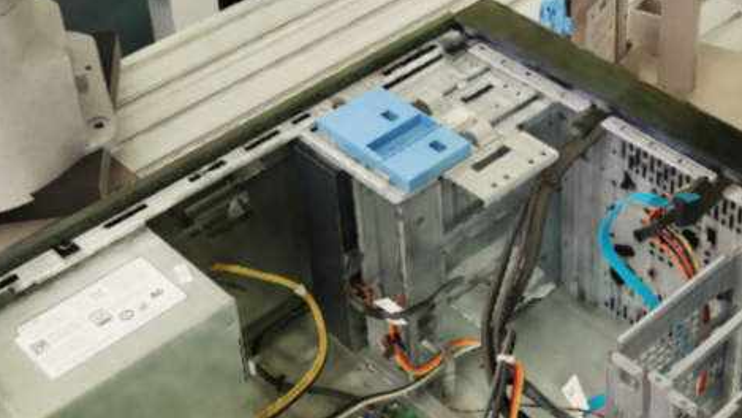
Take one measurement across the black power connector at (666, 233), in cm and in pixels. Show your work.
Physical span ~ 3.7 cm
Endpoints: (648, 215), (696, 261)
Apparent span = sqrt((696 - 648)**2 + (261 - 215)**2) = 66 px
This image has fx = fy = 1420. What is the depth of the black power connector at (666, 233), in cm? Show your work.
Distance from the camera = focal length * physical span / apparent span = 1420 * 3.7 / 66 = 79.6 cm
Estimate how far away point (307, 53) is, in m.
1.205
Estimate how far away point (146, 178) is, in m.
0.796
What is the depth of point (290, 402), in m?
0.836
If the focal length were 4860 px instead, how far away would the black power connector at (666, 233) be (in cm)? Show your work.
Distance from the camera = focal length * physical span / apparent span = 4860 * 3.7 / 66 = 272.5 cm
